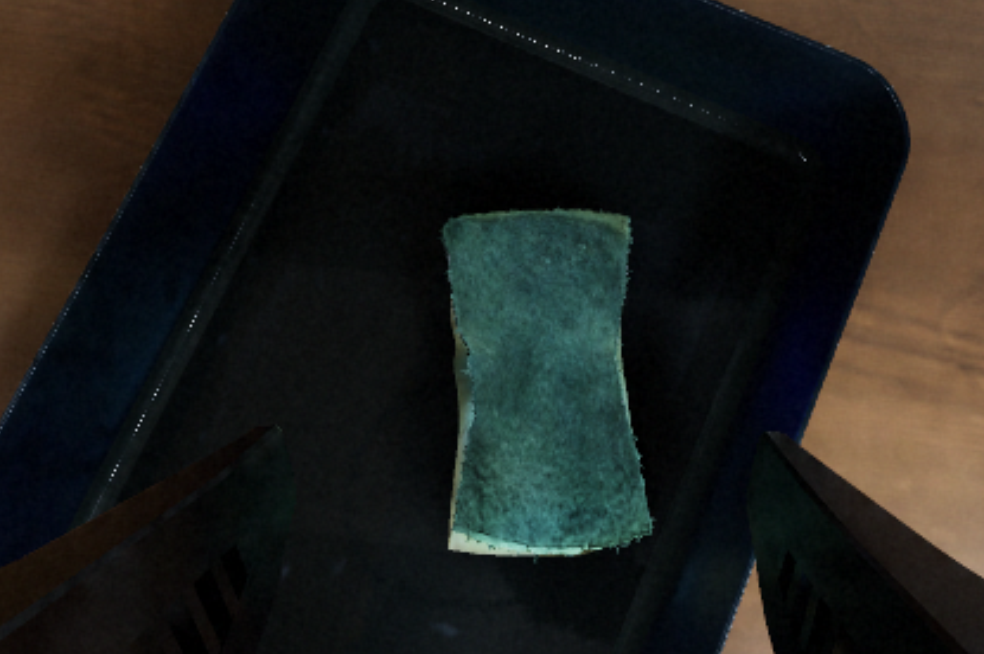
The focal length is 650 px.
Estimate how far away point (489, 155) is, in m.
0.214
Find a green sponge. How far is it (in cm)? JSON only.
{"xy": [534, 373], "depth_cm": 18.1}
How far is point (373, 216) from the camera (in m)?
0.211
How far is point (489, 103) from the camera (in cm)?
21.7
